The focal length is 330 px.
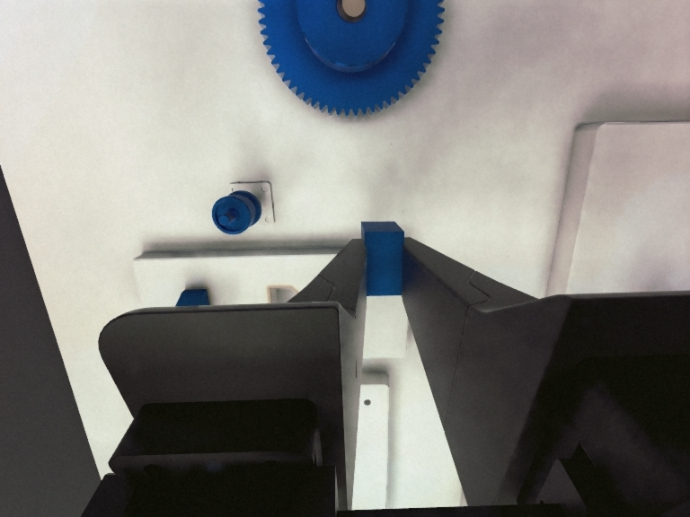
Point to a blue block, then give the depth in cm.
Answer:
[387,241], 10.0 cm

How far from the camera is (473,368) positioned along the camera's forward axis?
6.2 cm

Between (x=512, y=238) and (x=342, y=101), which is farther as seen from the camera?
(x=512, y=238)

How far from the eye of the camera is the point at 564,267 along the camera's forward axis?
0.139 m

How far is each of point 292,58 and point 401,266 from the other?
0.264ft

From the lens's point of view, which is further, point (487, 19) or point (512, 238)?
point (512, 238)

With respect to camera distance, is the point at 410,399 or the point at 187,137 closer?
the point at 187,137

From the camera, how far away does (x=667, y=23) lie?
4.75 inches

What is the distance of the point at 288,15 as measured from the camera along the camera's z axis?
4.36 inches

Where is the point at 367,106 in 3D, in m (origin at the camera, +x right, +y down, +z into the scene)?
(0.008, -0.055, 0.119)

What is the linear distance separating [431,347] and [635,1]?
0.145 m

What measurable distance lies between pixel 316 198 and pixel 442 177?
5.3 cm

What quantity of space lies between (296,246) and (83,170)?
92mm

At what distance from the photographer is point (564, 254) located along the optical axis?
13.8cm

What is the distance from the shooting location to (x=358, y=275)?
7.7 cm

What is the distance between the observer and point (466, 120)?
130mm

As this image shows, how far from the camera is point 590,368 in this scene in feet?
0.132

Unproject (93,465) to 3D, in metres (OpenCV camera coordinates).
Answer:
(-0.145, 0.119, 0.191)
